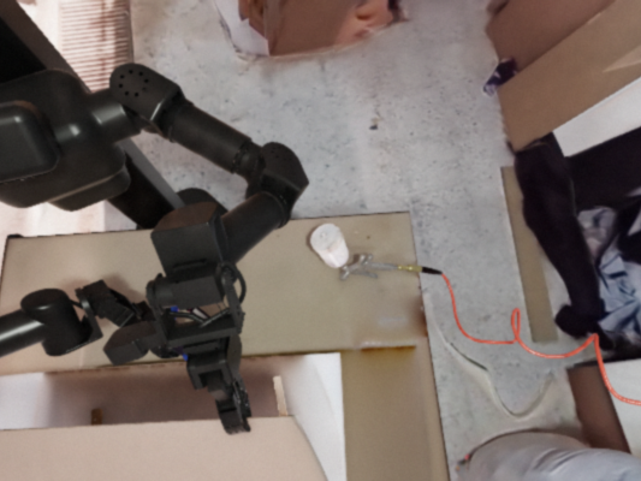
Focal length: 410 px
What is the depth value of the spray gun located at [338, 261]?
Around 1.127 metres.
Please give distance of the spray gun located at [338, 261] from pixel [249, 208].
The distance is about 0.492 metres.
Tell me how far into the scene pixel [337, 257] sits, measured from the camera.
It's about 1.117 metres away.
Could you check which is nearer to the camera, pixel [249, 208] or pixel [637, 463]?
Going with pixel [249, 208].
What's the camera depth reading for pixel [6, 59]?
Pixel [6, 59] sits about 0.780 metres away.
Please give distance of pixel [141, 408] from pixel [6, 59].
roughly 0.826 metres
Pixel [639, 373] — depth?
I'd estimate 1.688 metres.
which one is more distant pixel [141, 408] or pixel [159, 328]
Looks like pixel [141, 408].
